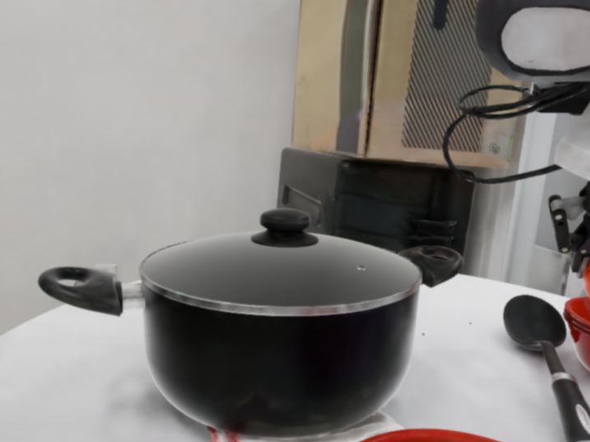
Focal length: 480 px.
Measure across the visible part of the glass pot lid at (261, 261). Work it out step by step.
Real size ≈ 24.1 cm
Edge pixels: (141, 261), (413, 261)
Size in the image = 413 − 141 = 272 px
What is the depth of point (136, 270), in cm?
159.9
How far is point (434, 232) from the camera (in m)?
1.103
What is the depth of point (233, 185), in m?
1.631
